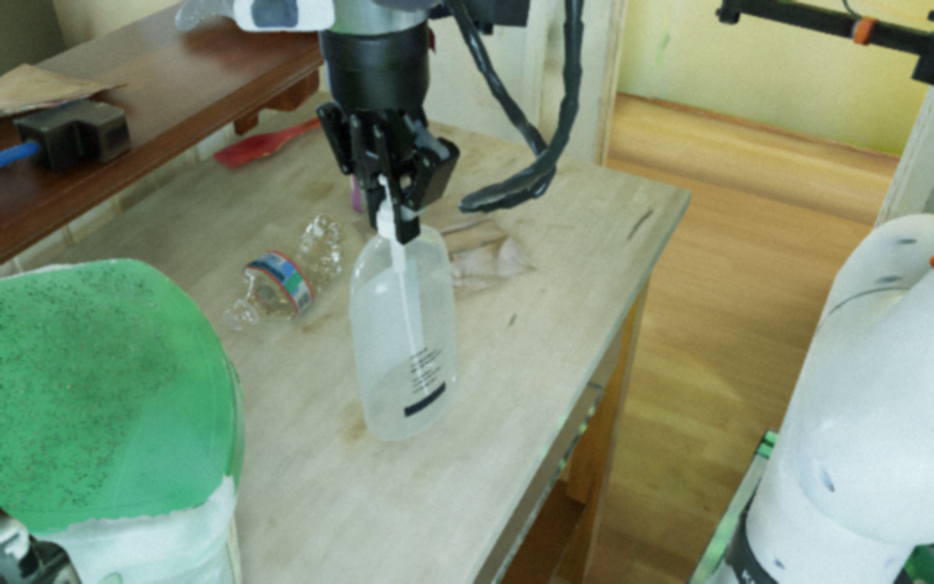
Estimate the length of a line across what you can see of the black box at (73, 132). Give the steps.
True size ≈ 6.3 cm
Endpoints: (64, 103), (83, 160)
Size in pixels = √((83 − 64)² + (160 − 103)²) = 60 px
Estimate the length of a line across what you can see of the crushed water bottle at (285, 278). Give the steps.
True size ≈ 7.6 cm
Endpoints: (267, 251), (305, 306)
Size in pixels = √((305 − 267)² + (306 − 251)²) = 67 px
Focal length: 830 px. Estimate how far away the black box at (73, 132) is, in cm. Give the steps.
Depth = focal length × true size / size in pixels = 830 × 6.3 / 60 = 87.2 cm
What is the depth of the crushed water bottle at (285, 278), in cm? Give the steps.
Depth = focal length × true size / size in pixels = 830 × 7.6 / 67 = 94.1 cm
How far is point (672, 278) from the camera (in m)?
2.466
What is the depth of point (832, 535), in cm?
55.9
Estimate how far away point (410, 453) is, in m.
0.795
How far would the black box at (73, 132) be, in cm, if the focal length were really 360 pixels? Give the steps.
Depth = focal length × true size / size in pixels = 360 × 6.3 / 60 = 37.8 cm
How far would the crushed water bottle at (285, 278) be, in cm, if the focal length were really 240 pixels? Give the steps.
Depth = focal length × true size / size in pixels = 240 × 7.6 / 67 = 27.2 cm
